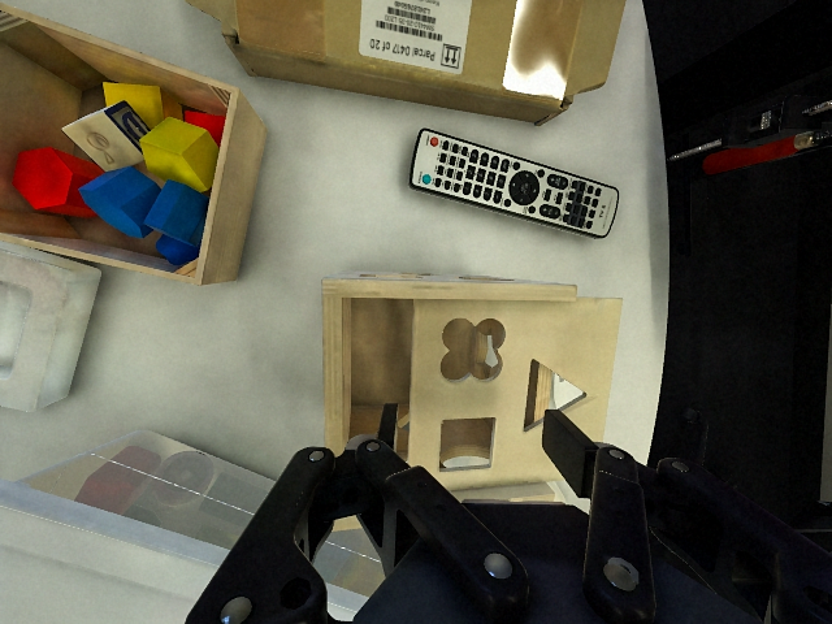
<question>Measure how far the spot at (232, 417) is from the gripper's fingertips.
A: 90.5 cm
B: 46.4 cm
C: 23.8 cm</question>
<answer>C</answer>
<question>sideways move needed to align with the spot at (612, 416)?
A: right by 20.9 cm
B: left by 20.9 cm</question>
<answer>A</answer>
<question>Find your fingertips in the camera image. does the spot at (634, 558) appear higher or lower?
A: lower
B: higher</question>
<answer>A</answer>
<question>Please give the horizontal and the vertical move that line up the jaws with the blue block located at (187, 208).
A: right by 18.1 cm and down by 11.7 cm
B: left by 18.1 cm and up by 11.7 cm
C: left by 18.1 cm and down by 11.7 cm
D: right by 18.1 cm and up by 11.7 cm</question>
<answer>B</answer>
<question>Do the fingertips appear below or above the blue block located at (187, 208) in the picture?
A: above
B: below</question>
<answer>B</answer>
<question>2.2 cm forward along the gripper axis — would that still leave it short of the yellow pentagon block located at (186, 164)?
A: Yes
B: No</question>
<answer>A</answer>
